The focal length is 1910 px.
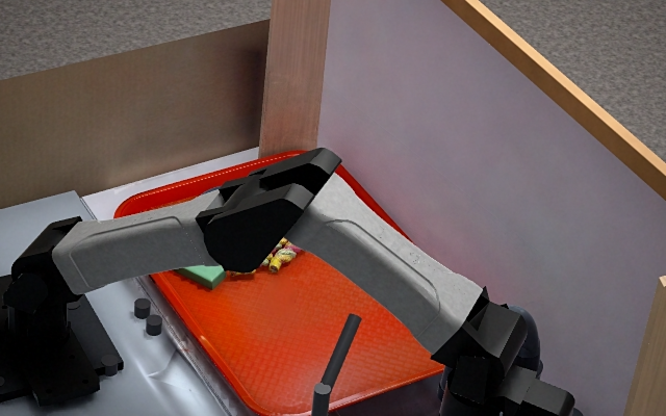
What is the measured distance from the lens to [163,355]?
2.060 m

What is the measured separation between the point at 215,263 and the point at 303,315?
301mm

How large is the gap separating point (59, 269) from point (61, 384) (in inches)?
5.30

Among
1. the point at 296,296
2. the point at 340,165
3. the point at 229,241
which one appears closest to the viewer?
the point at 229,241

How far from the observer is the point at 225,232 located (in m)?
1.785

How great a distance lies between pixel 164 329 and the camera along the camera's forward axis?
209.2 cm

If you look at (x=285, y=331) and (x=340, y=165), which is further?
(x=340, y=165)

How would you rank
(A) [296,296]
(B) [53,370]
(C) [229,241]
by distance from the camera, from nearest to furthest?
(C) [229,241]
(B) [53,370]
(A) [296,296]

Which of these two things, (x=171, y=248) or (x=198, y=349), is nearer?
(x=171, y=248)

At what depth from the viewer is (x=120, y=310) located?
2.110 m

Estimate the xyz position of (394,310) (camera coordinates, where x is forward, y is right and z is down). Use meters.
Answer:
(1.780, 0.058, 0.096)

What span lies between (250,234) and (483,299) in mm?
227

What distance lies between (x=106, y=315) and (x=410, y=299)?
1.533 feet

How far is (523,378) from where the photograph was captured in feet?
5.932

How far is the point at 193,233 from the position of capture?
1.820 meters

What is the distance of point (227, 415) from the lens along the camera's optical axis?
6.549 ft

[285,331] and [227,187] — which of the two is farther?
[285,331]

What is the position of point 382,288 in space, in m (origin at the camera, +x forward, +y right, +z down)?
(1.773, 0.046, 0.075)

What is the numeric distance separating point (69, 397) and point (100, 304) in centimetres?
16.5

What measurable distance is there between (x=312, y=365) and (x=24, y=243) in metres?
0.380

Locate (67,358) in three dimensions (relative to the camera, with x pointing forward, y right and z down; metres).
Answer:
(2.014, -0.281, 0.159)

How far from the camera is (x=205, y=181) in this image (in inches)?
89.28

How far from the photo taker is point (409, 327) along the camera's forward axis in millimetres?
1781
